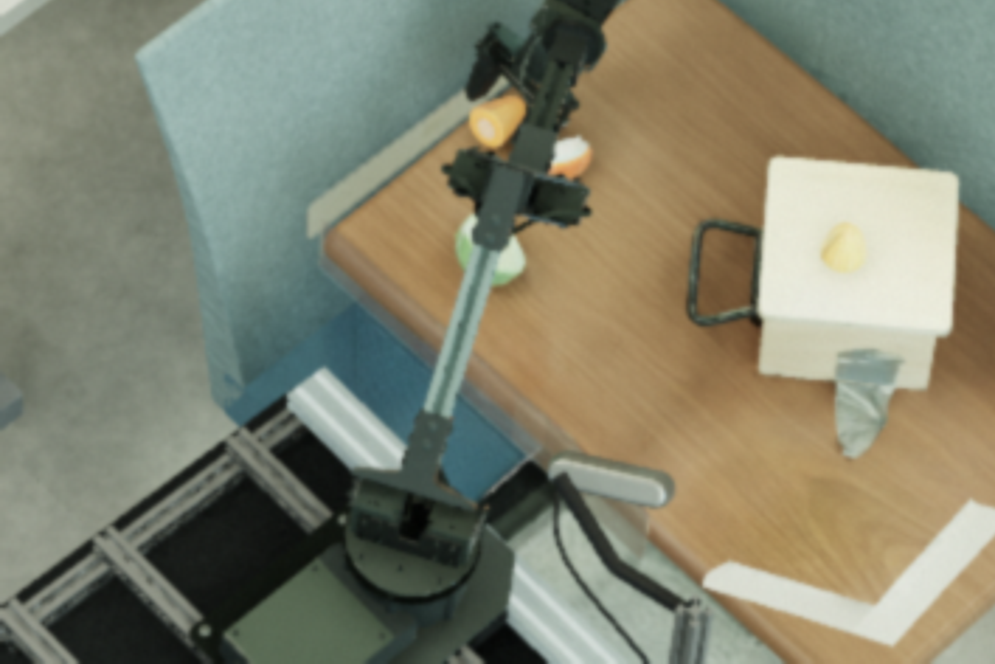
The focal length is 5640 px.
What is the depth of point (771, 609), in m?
4.289
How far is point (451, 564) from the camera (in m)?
4.180
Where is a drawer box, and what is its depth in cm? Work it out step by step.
Position in the image: (850, 330)
Edge pixels: (844, 455), (866, 166)
Apparent size = √((866 - 844)² + (455 - 166)²) = 290 px
Real size ≈ 22.6 cm
Distance = focal length · real size / apparent size = 5640 · 22.6 / 290 = 439.5 cm
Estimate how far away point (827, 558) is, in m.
4.319
